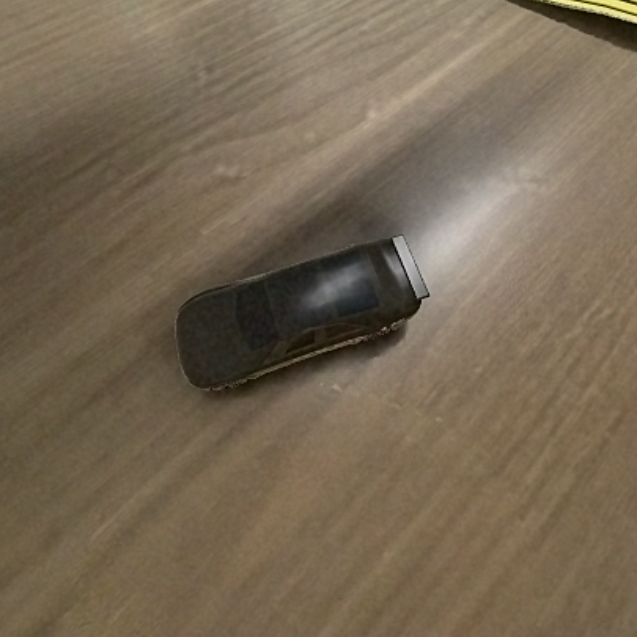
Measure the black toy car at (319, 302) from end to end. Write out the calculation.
Actual span: about 7.2 cm
Edge pixels: (177, 352), (418, 269)
Apparent span = sqrt((418 - 177)^2 + (352 - 269)^2) = 255 px
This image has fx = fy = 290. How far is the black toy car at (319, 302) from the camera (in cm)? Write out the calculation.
Depth = focal length * actual span / apparent span = 290 * 7.2 / 255 = 8.2 cm
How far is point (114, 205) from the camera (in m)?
0.107
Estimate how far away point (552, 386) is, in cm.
9.4
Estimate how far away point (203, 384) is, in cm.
7.9
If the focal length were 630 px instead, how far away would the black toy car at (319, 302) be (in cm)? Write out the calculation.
Depth = focal length * actual span / apparent span = 630 * 7.2 / 255 = 17.8 cm
